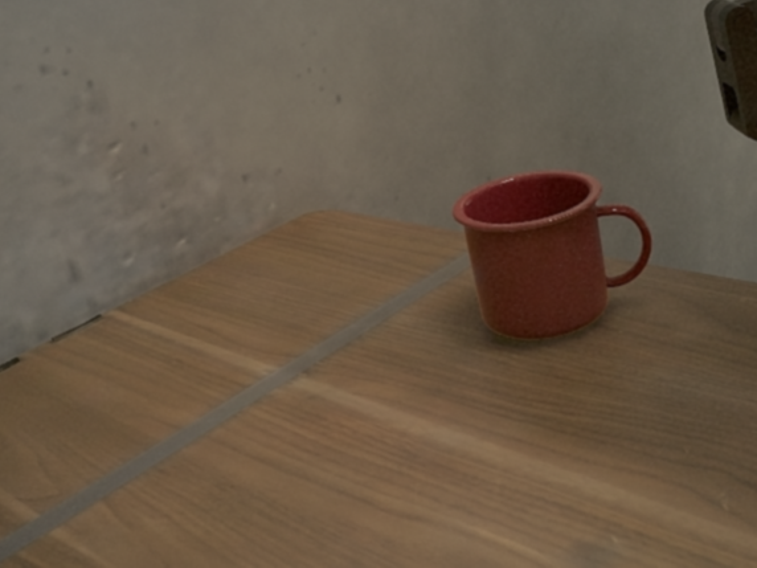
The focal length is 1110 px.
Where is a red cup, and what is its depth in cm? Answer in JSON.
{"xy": [506, 219], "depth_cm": 71.5}
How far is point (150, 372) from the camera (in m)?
0.745
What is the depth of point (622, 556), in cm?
47.6
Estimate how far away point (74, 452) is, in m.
0.666
